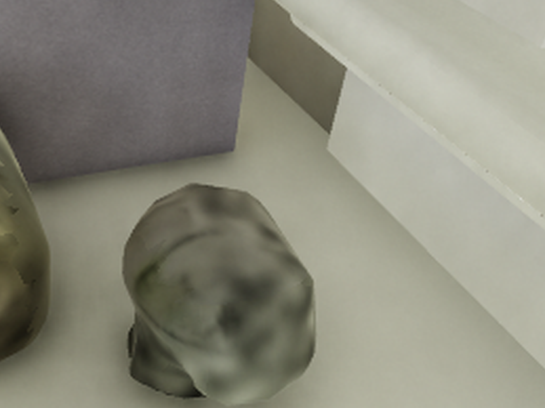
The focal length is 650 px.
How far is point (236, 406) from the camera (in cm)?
17.9
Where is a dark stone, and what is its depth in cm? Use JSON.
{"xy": [198, 341], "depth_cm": 14.6}
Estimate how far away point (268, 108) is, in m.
0.328
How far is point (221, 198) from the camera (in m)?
0.166
